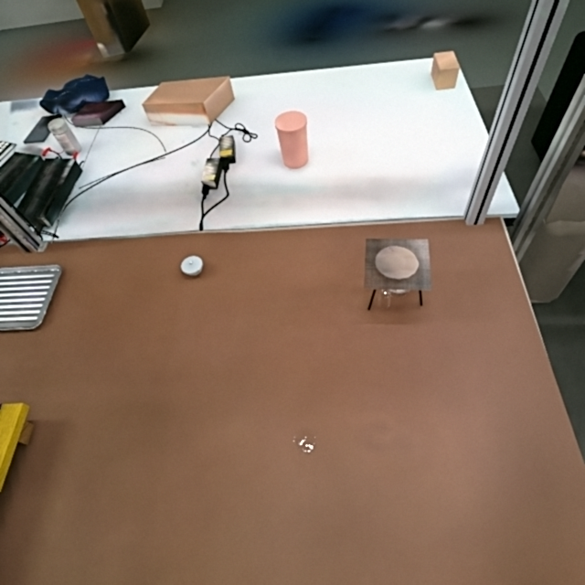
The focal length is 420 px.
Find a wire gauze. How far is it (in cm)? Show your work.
Pixel: (383, 274)
Opposite edges: (364, 263), (429, 265)
Apparent size = sqrt((429 - 364)**2 + (265 - 263)**2) = 65 px
Real size ~ 12.5 cm
Depth = focal length * real size / apparent size = 420 * 12.5 / 65 = 80.8 cm
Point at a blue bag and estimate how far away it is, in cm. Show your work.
Pixel: (96, 87)
Opposite edges: (42, 108), (105, 83)
Apparent size = sqrt((105 - 42)**2 + (108 - 83)**2) = 68 px
Real size ~ 23.2 cm
Depth = focal length * real size / apparent size = 420 * 23.2 / 68 = 143.3 cm
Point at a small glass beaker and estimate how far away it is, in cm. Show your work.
Pixel: (302, 442)
Opposite edges: (299, 429), (311, 453)
Apparent size = sqrt((311 - 299)**2 + (453 - 429)**2) = 27 px
Real size ~ 5.0 cm
Depth = focal length * real size / apparent size = 420 * 5.0 / 27 = 77.8 cm
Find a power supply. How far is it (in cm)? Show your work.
Pixel: (46, 209)
Opposite edges: (32, 181), (66, 200)
Apparent size = sqrt((66 - 32)**2 + (200 - 181)**2) = 39 px
Real size ~ 11.8 cm
Depth = focal length * real size / apparent size = 420 * 11.8 / 39 = 127.1 cm
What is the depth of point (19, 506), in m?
0.774
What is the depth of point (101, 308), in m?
1.002
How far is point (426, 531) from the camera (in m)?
0.682
